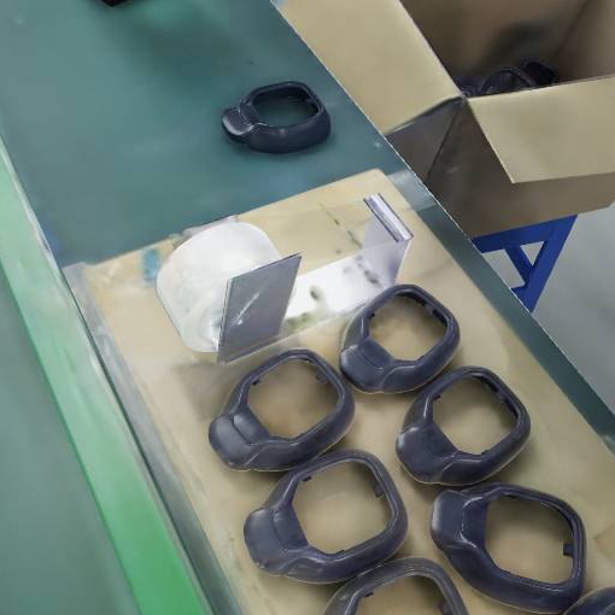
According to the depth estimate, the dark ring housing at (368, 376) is 521 mm from the camera.
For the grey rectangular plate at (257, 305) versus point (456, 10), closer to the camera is the grey rectangular plate at (257, 305).
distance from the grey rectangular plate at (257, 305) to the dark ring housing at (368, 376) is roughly 114 mm
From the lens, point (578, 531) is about 458 mm away.
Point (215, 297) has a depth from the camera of 453 mm.
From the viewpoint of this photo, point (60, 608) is 432 mm away.
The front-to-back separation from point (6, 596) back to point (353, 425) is 88 mm.
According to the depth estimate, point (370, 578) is 427 mm from the camera.
